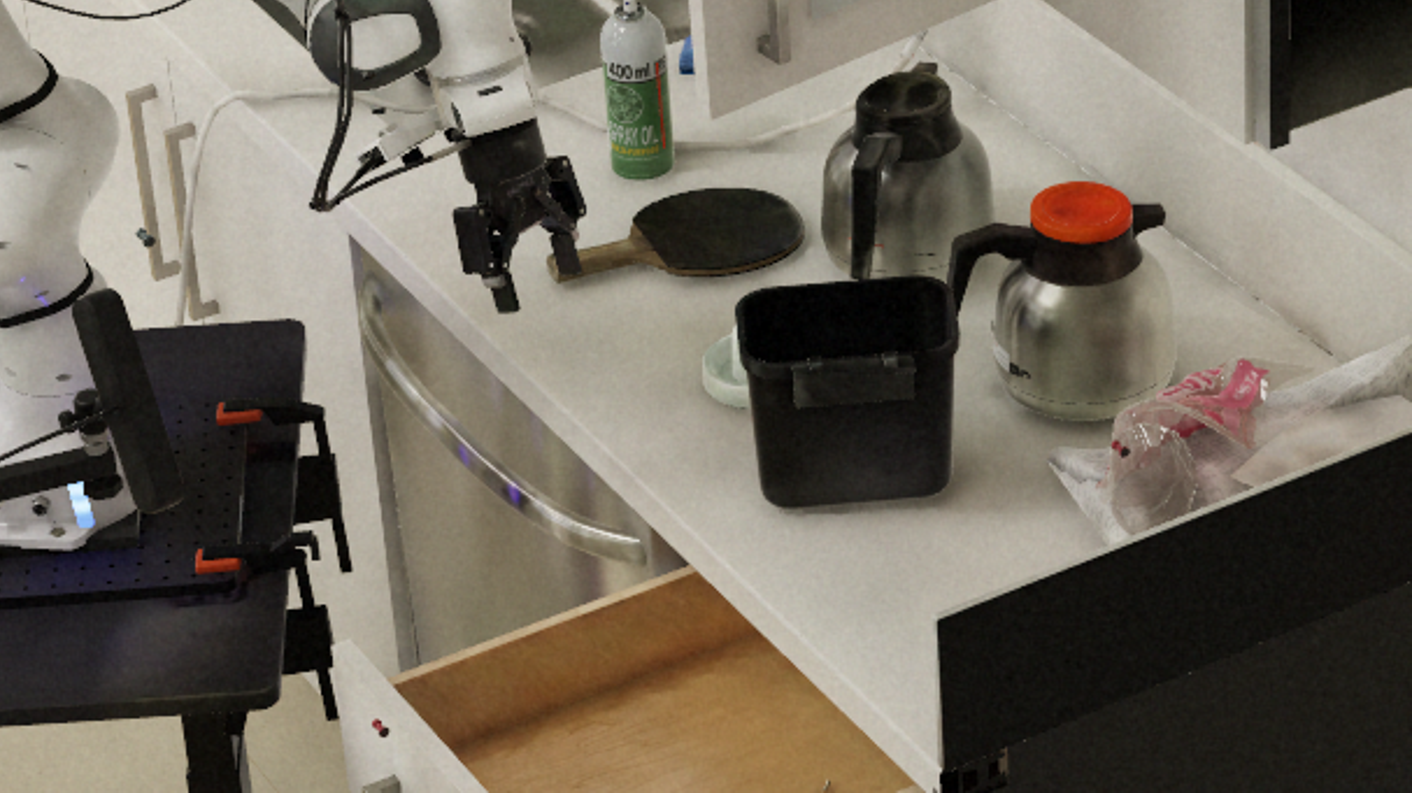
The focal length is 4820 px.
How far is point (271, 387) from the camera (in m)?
4.611
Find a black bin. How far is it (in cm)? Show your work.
Pixel: (831, 396)
Opposite edges: (844, 281), (862, 502)
Size in pixels = √((862 - 844)² + (502 - 281)²) = 222 px
True size ≈ 19.5 cm
Depth = focal length × true size / size in pixels = 4820 × 19.5 / 222 = 423.4 cm
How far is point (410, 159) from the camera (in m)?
4.213
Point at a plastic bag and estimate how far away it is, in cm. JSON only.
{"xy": [1143, 480], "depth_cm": 405.3}
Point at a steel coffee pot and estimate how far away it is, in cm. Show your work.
Pixel: (1087, 349)
Opposite edges: (990, 328), (1174, 304)
Size in pixels = √((1174 - 990)² + (328 - 304)²) = 186 px
True size ≈ 16.6 cm
Depth = focal length × true size / size in pixels = 4820 × 16.6 / 186 = 430.2 cm
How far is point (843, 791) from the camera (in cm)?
416.0
